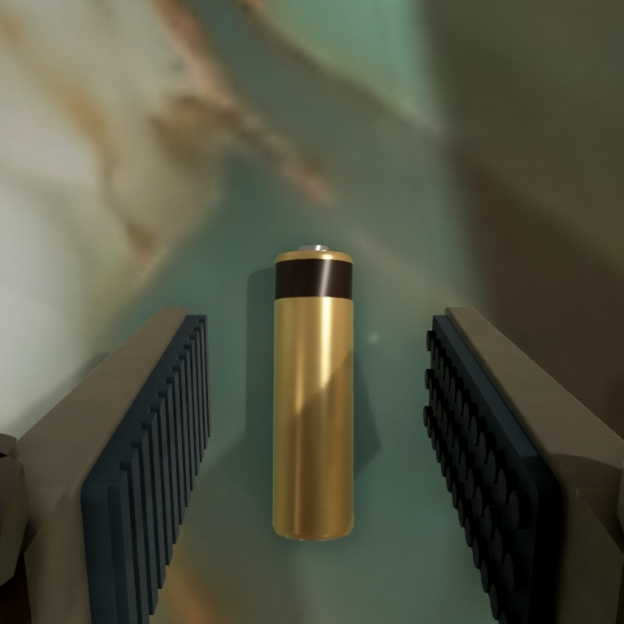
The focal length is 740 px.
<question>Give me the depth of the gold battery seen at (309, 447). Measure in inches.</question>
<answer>Approx. 4.8 in</answer>
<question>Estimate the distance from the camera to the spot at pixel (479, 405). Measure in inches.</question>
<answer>Approx. 3.2 in</answer>
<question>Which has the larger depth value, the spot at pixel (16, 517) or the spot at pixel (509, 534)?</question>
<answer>The spot at pixel (509, 534)</answer>
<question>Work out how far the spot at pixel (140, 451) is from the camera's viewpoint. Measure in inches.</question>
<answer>Approx. 2.7 in</answer>
